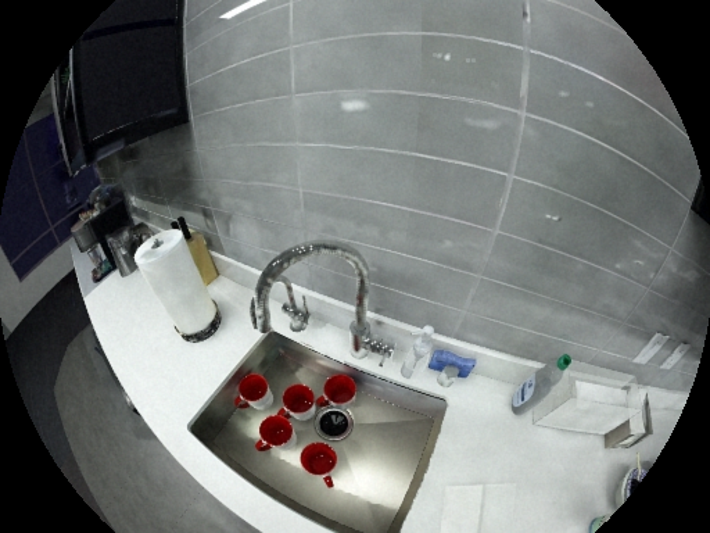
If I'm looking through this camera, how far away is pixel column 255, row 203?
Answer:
It's roughly 0.601 m from the lens.
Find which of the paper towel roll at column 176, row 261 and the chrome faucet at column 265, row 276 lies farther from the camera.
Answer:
I'd go with the paper towel roll.
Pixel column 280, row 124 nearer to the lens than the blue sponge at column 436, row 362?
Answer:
yep
